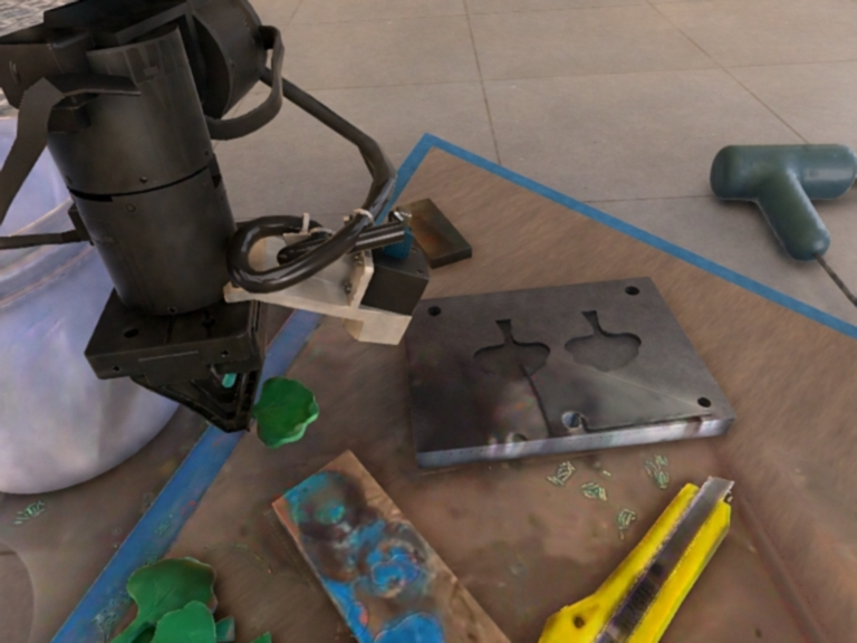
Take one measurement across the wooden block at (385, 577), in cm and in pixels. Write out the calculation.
Real size ≈ 5.3 cm
Opposite edges: (341, 615), (427, 543)
Size in the image = √((427 - 341)² + (615 - 543)²) = 112 px
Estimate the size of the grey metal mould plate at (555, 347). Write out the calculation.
Real size ≈ 20.0 cm
Opposite edges: (408, 385), (698, 352)
Size in the image = √((698 - 408)² + (385 - 352)²) = 292 px
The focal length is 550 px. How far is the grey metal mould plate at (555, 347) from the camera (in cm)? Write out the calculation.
Depth = focal length × real size / size in the image = 550 × 20.0 / 292 = 37.7 cm
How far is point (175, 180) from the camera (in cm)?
20.9
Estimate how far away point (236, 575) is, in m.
0.302
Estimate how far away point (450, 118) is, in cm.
83.3
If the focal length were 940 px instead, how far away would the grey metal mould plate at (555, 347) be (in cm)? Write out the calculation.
Depth = focal length × real size / size in the image = 940 × 20.0 / 292 = 64.4 cm
